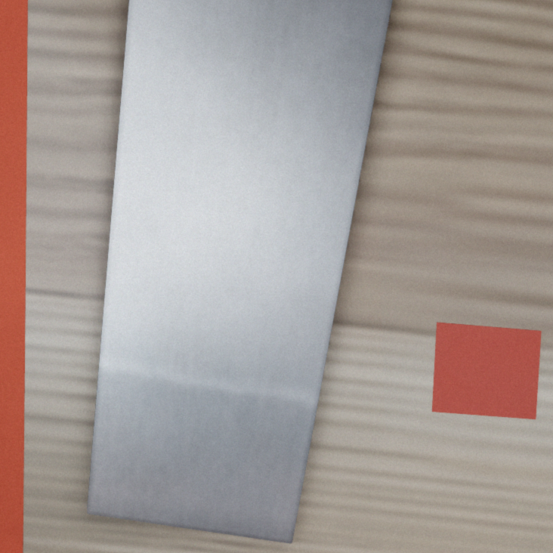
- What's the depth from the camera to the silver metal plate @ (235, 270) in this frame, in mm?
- 191 mm
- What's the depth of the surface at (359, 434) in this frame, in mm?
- 208 mm
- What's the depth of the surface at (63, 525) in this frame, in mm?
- 220 mm
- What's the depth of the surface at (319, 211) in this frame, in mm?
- 185 mm
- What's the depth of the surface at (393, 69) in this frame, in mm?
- 177 mm
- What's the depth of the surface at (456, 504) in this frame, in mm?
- 214 mm
